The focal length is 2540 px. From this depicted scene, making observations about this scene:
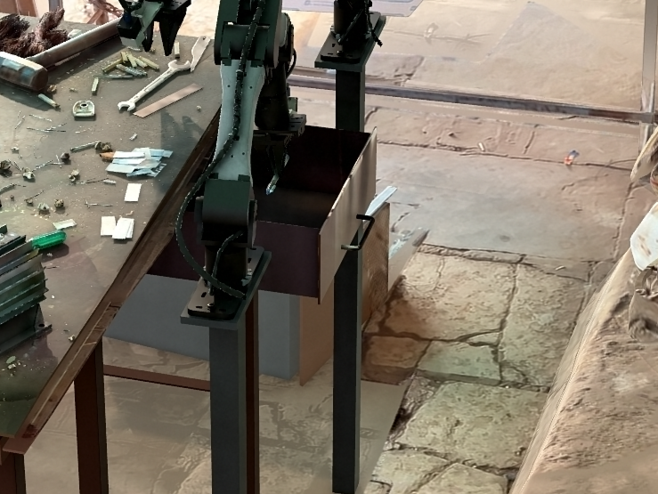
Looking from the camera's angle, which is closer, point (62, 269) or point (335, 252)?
point (62, 269)

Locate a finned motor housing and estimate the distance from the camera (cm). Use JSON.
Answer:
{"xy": [6, 295], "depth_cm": 355.4}

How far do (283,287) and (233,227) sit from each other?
468 mm

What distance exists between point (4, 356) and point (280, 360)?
1.733 metres

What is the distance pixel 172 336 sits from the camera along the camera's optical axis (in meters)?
5.353

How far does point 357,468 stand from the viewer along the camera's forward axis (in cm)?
492.7

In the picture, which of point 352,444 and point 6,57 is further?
point 352,444

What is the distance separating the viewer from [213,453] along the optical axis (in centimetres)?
387.6

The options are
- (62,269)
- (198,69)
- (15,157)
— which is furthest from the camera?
(198,69)

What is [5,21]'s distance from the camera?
4.433 m

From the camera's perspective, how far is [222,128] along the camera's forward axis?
372.1cm

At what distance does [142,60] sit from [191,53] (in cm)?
9.0

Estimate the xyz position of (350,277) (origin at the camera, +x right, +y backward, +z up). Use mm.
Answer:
(39, -4686, -56)

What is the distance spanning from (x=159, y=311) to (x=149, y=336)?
74mm

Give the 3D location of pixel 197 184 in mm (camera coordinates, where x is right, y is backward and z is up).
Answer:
(-191, -3678, 90)

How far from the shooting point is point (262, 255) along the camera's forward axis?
12.464 feet

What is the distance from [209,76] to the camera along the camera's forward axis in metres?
4.345

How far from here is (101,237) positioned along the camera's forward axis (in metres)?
3.867
